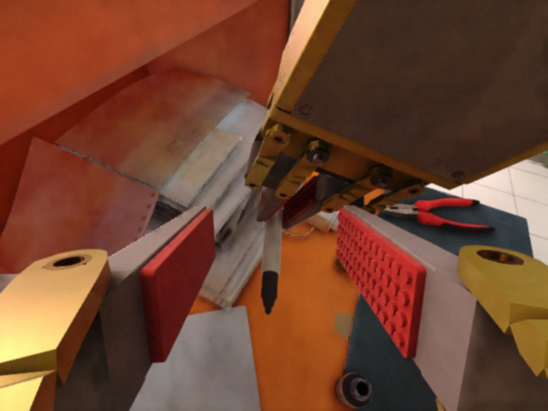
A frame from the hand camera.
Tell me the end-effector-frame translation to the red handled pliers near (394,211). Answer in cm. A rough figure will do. 19 cm right / 5 cm down / 26 cm forward.
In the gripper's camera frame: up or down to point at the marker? Down.
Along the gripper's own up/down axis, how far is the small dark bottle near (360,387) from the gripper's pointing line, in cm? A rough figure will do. 17 cm down.
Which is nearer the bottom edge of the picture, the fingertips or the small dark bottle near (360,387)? The small dark bottle near (360,387).
